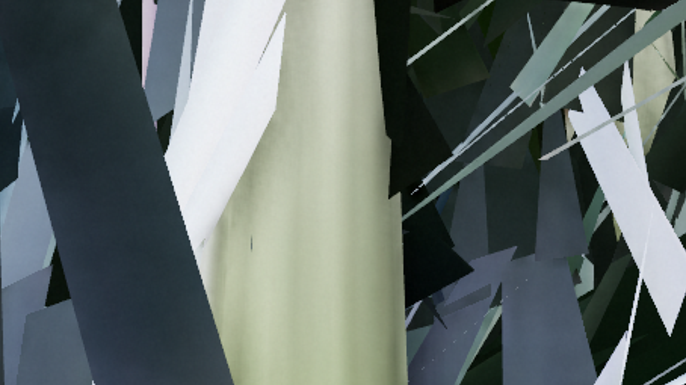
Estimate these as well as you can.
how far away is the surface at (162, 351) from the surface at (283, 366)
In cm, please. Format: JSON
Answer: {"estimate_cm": 2}
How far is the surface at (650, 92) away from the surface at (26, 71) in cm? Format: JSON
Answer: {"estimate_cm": 10}
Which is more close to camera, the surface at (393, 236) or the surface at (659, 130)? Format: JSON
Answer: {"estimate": "surface at (393, 236)"}
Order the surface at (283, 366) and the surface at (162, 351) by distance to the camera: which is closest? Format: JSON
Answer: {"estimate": "surface at (162, 351)"}
